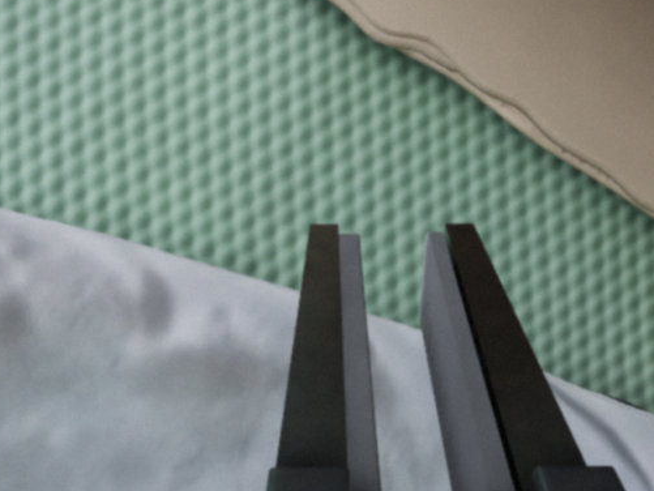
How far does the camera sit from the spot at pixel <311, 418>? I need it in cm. 6.4
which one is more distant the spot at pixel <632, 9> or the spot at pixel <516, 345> spot at pixel <632, 9>
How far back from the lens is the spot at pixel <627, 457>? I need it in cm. 17.1
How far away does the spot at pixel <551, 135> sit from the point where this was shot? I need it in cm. 18.4
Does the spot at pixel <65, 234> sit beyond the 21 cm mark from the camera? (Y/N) N
